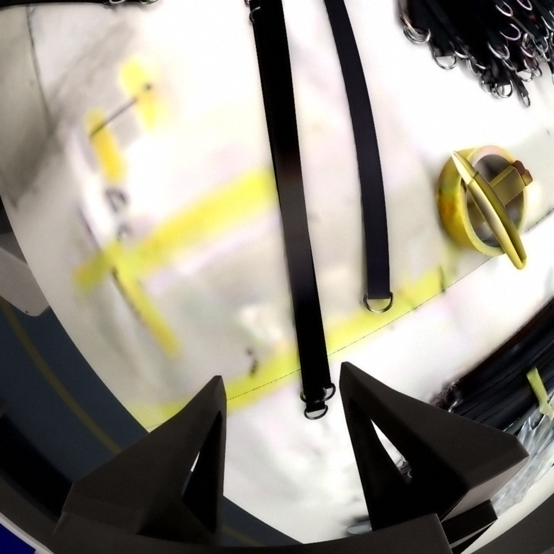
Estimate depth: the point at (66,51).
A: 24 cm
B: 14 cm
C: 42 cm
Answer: B: 14 cm
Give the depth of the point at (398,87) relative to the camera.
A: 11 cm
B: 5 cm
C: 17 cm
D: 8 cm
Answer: C: 17 cm
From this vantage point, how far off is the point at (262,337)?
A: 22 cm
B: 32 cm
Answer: A: 22 cm
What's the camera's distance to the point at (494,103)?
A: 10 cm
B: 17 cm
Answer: B: 17 cm
